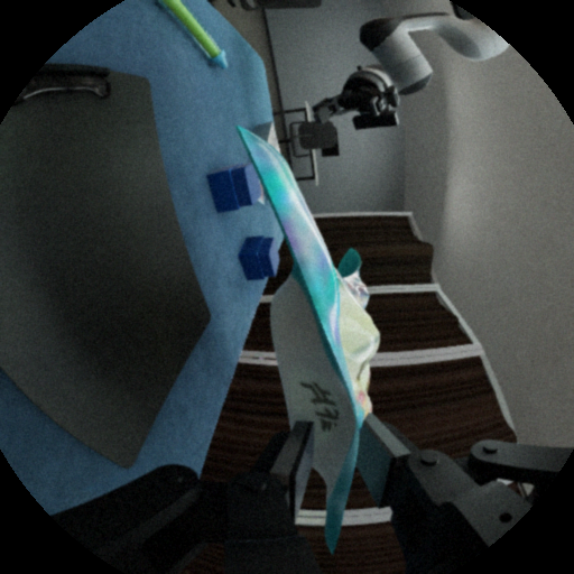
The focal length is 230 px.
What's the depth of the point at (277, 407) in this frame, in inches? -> 23.8 in
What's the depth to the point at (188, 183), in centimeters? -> 24.6 cm
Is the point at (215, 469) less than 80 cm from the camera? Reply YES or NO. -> YES
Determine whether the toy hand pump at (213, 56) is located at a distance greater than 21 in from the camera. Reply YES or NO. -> NO
